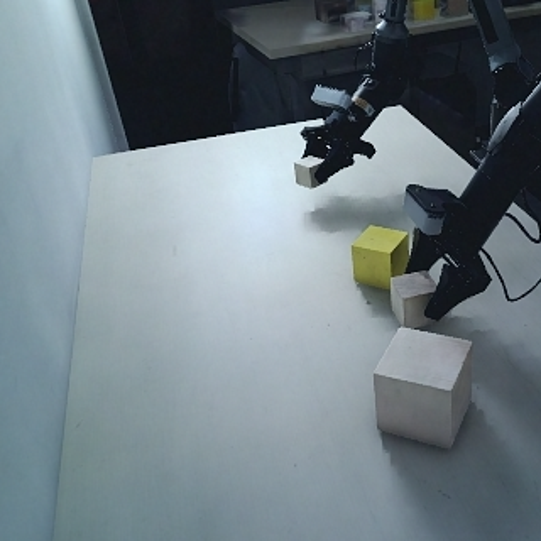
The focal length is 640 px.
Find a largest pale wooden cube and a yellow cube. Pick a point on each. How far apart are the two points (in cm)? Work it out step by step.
Largest pale wooden cube: pixel (431, 369), depth ≈ 63.2 cm
Yellow cube: pixel (382, 252), depth ≈ 86.0 cm
Gap in the image plane ≈ 12.8 cm
Depth gap = 86.0 − 63.2 = 22.8 cm
Straight-line distance = √(gap in the image plane² + depth gap²) = √(12.8² + 22.8²) = 26.1 cm
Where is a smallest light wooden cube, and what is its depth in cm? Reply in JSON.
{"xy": [306, 180], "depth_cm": 108.2}
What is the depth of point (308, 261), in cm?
96.4
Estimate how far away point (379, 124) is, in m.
1.42
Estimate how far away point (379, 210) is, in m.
1.08
